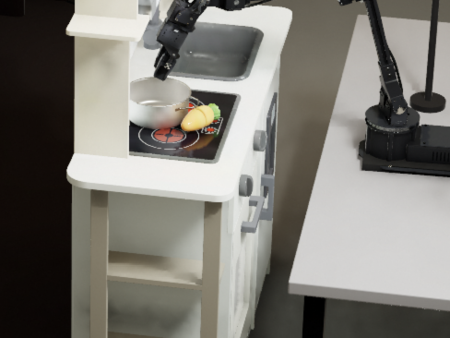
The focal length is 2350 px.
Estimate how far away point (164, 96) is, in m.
4.25
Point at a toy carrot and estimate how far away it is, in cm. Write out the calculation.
Position in the image: (189, 125)
Endpoints: (182, 120), (205, 120)
Size in the image = 205 - 182 = 23 px
Actual size ≈ 4.2 cm
Depth = focal length * actual size / size in the image = 2350 * 4.2 / 23 = 429.1 cm
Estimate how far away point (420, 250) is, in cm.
404.7
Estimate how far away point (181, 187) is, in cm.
398.8
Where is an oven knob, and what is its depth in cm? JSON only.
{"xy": [257, 139], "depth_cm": 426.9}
